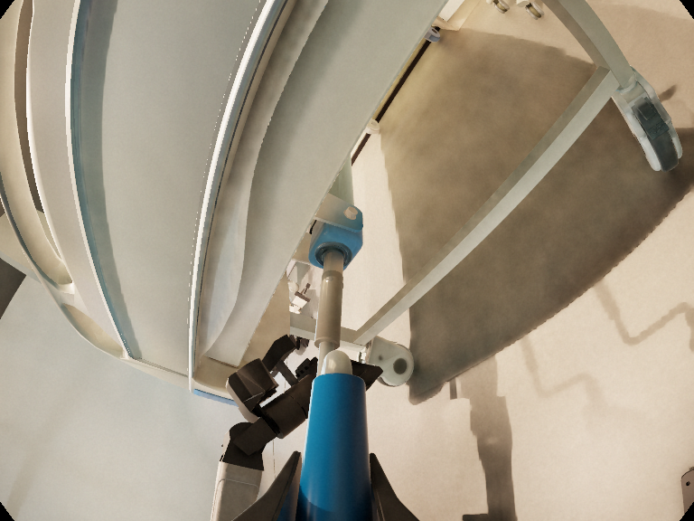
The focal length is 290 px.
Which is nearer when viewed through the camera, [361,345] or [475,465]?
[475,465]

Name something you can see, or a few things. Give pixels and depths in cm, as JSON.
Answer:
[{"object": "bed crank", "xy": [340, 429], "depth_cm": 8.1}]

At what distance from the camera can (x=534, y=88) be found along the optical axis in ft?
1.95

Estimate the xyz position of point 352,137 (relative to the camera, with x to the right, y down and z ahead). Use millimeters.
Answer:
(4, -90, 199)

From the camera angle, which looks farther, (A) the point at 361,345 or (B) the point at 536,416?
(A) the point at 361,345

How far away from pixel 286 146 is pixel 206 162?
0.07 meters

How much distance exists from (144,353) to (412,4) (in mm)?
558

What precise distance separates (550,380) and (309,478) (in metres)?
0.49

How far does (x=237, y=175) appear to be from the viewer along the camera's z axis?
0.19 m

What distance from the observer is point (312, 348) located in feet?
5.25

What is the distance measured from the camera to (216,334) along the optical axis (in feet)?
1.17

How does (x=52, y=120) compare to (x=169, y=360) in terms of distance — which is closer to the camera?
(x=52, y=120)

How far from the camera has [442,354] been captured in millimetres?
664

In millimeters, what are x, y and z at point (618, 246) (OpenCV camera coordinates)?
(446, -23, 331)

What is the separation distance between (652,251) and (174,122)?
1.921 ft

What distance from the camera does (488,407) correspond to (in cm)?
47.6

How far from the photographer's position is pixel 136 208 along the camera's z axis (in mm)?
182

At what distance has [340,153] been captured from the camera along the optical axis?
209mm
